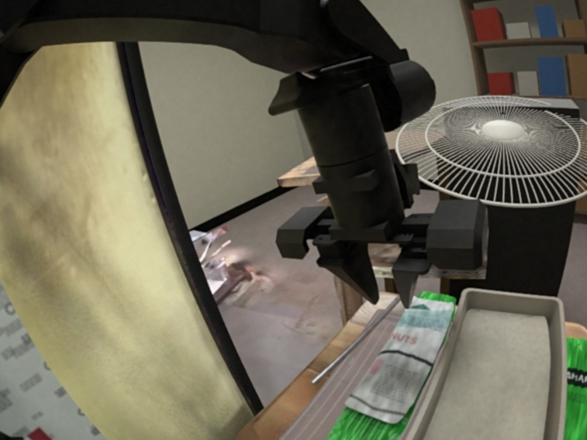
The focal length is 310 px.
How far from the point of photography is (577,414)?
0.529 ft

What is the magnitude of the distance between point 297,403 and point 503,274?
79.5cm

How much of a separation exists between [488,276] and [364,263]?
2.561 feet

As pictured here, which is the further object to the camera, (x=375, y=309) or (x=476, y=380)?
(x=375, y=309)

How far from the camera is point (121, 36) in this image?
0.129 m

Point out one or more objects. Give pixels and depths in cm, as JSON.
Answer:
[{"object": "single silver rod", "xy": [315, 379], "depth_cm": 29.7}, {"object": "white printed packet", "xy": [397, 371], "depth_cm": 27.5}]

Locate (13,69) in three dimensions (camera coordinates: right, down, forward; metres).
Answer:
(-0.157, -0.085, 0.105)

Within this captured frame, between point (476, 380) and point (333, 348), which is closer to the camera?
point (476, 380)

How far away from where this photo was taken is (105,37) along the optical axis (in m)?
0.125

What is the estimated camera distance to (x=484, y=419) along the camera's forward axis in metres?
0.164

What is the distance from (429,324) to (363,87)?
0.276 m

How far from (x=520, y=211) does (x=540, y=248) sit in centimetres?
12.7

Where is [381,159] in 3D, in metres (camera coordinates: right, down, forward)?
(0.062, -0.042, 0.205)

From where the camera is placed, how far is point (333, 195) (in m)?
0.224

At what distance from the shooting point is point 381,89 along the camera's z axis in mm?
214

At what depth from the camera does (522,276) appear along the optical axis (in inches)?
28.62

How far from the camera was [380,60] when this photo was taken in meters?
0.183

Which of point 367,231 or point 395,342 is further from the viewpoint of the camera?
point 395,342
